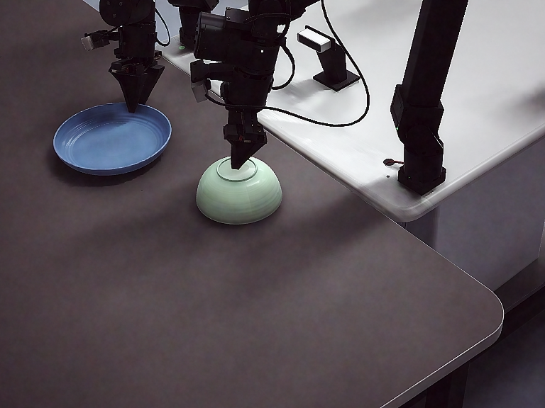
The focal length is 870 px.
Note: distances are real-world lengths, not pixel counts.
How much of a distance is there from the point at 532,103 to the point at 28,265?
0.892m

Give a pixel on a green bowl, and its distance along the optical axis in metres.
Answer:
(262, 197), 1.311 metres

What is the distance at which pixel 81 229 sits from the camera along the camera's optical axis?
4.333 feet

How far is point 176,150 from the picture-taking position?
1470 mm

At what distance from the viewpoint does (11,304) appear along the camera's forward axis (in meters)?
1.202

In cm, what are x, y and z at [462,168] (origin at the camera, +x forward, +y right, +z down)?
(139.6, 30.4, -5.6)

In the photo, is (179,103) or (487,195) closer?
(179,103)

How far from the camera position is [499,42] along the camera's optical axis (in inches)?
66.40

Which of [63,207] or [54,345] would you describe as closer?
[54,345]

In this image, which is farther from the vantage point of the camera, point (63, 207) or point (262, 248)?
point (63, 207)

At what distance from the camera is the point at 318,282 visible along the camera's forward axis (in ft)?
3.983

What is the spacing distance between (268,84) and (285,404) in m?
0.443

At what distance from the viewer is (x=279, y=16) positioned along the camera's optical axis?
113.6 centimetres

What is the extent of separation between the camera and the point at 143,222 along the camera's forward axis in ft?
4.359

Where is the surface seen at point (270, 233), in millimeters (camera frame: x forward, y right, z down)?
(1298, -3, 44)

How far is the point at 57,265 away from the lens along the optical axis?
1259 millimetres

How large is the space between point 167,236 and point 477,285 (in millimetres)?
456

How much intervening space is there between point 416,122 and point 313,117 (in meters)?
0.299

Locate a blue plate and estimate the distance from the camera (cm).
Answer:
(101, 132), 151.1 cm
